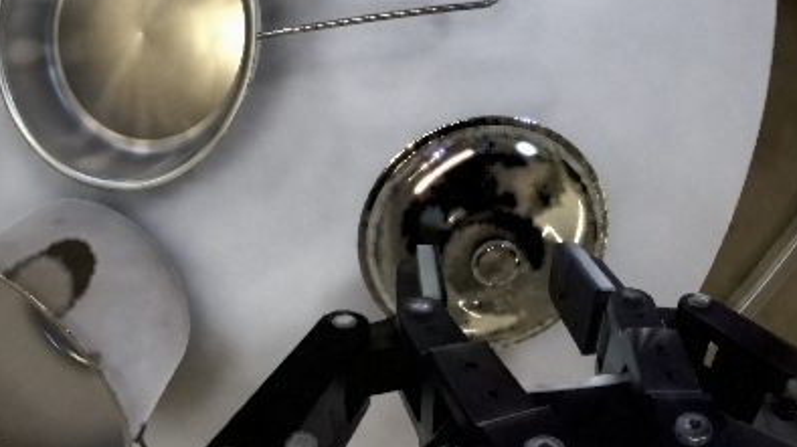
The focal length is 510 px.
The off-center distance of the small steel frying pan located at (134, 23) from the gripper centerline is 4.9 inches left.
Out of the spot at pixel (263, 25) and the spot at pixel (122, 197), the TCP is closer to the spot at pixel (263, 25).
The distance from the camera to the small steel frying pan located at (134, 23) is 6.3 inches.
Straight-line range from the fingertips to the spot at pixel (144, 87): 5.3 inches.
